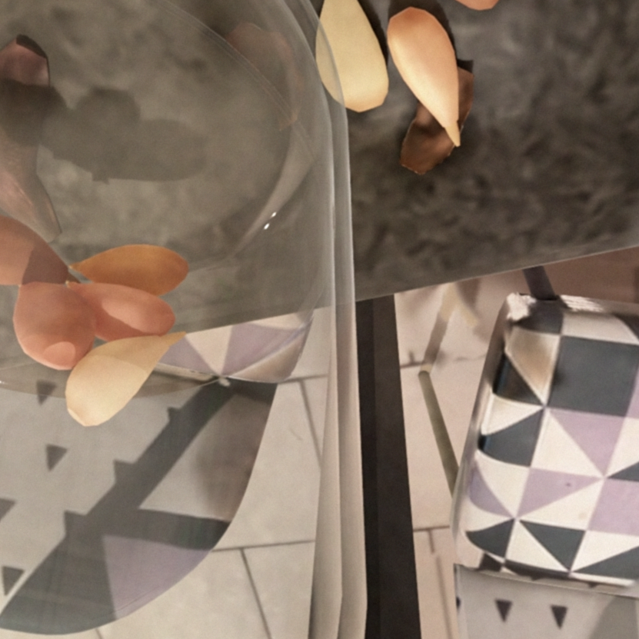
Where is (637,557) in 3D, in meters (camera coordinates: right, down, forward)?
(0.264, 0.198, 0.654)

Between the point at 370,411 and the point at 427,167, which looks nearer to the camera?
the point at 427,167

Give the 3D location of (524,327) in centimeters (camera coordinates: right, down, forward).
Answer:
(14.9, 0.6, 57.2)

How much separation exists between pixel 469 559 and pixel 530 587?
67 mm

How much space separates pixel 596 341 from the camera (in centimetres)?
56.6

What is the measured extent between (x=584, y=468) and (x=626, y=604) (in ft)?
0.58

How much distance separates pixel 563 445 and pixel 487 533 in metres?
0.11

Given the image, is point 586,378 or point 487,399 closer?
point 586,378

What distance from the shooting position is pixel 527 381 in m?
0.58

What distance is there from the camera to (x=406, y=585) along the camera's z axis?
0.56m

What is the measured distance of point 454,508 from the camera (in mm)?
687

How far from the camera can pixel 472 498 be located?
647mm

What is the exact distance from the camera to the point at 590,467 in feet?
2.01

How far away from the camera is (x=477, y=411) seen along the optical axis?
635 millimetres

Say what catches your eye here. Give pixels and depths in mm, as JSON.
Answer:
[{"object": "garlic clove", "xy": [414, 31], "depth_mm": 166}]

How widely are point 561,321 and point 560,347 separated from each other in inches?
0.76

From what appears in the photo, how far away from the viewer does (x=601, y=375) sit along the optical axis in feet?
1.89

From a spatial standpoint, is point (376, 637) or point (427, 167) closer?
point (427, 167)
